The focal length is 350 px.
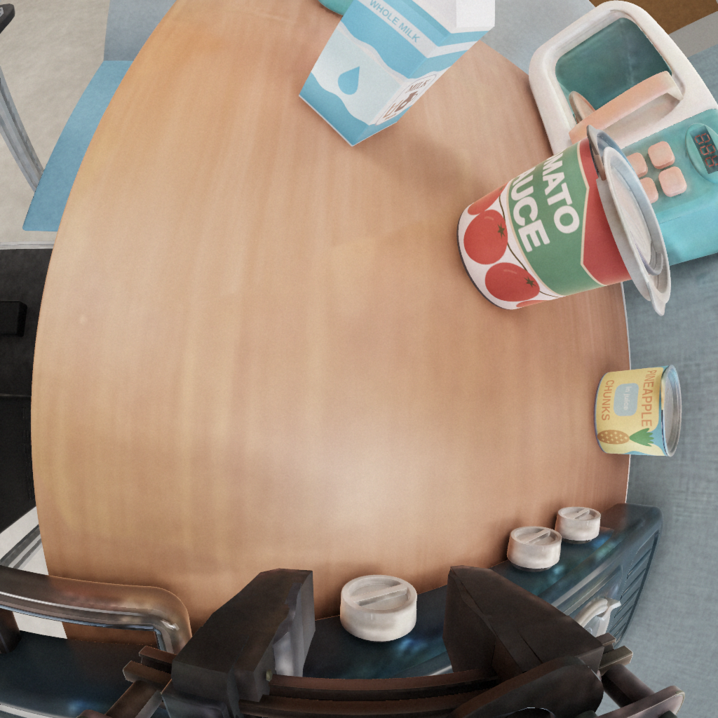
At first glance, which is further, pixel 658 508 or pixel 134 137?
pixel 658 508

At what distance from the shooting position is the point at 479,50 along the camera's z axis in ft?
0.71

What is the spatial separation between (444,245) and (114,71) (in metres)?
0.44

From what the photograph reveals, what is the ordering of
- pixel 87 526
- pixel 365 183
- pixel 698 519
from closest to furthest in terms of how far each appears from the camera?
pixel 87 526, pixel 365 183, pixel 698 519

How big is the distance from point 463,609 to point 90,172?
176 millimetres

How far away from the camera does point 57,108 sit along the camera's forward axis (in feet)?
1.78

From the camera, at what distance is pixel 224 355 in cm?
11.0

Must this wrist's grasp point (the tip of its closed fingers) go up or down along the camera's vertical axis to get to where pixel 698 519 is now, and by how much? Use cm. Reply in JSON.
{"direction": "down", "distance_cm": 6.8}

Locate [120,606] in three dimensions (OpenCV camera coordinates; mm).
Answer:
(-68, 70, 67)

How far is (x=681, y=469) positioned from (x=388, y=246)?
30.6 centimetres

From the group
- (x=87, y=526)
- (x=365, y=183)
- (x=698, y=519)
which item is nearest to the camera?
(x=87, y=526)

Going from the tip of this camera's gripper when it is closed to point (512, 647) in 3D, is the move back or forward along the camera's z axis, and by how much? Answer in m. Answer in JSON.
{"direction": "back", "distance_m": 0.037}

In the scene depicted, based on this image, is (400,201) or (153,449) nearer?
(153,449)

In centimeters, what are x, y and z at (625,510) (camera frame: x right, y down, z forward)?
(20.5, 11.6, 20.0)

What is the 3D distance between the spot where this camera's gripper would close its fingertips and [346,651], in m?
0.03

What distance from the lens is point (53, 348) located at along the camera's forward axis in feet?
0.27

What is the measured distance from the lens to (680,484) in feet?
0.66

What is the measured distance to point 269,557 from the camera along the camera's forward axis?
108mm

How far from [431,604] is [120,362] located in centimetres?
14.6

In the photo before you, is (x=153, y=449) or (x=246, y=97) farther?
(x=246, y=97)

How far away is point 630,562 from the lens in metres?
0.16

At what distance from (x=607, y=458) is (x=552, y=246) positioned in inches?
7.76

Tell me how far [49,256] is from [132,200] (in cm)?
59.3

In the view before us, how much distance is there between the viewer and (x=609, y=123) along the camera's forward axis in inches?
6.45

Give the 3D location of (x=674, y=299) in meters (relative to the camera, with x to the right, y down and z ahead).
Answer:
(0.279, -0.052, 0.223)

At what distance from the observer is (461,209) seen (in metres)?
0.17

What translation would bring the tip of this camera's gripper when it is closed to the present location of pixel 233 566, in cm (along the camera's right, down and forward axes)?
(-4.8, 0.4, 2.2)
